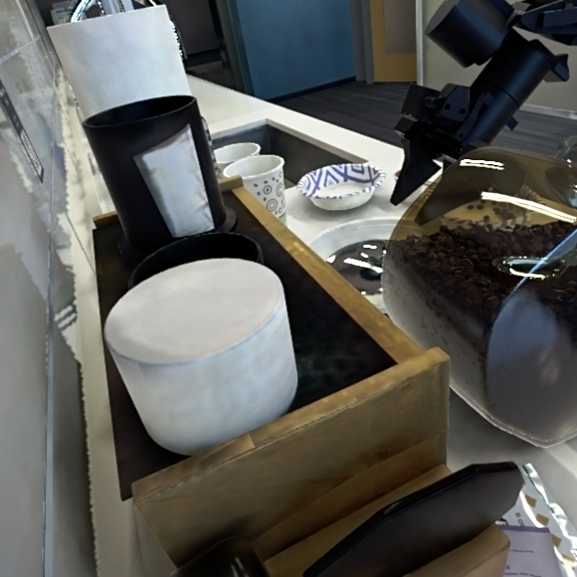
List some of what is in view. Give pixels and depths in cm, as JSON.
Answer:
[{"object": "dark flat slab", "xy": [439, 524], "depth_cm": 15.7}, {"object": "black holder", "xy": [169, 176], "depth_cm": 25.9}, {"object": "small white jar", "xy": [198, 338], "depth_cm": 14.1}, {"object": "empty patterned paper bowl", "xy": [356, 185], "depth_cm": 80.9}]

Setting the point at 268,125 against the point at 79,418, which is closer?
the point at 79,418

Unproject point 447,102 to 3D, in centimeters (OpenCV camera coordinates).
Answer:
(15.3, -17.9, 43.3)

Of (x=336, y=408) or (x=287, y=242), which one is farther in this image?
(x=287, y=242)

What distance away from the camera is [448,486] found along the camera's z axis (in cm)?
14.7

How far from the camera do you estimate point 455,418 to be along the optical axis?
0.381 metres

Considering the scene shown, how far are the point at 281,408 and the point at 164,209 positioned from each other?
0.507ft

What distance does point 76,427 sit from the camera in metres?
0.200

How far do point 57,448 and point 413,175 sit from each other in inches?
19.32

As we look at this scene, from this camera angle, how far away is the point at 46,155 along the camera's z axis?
460 millimetres

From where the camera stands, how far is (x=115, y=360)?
0.478 ft

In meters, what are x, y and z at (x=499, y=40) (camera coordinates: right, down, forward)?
(0.207, -0.243, 0.440)

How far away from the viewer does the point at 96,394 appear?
26.5cm

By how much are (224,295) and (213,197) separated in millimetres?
143

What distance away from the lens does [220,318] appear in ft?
0.486

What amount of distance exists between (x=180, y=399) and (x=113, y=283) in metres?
0.147

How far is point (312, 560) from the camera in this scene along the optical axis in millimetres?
177

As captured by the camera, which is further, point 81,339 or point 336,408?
point 81,339
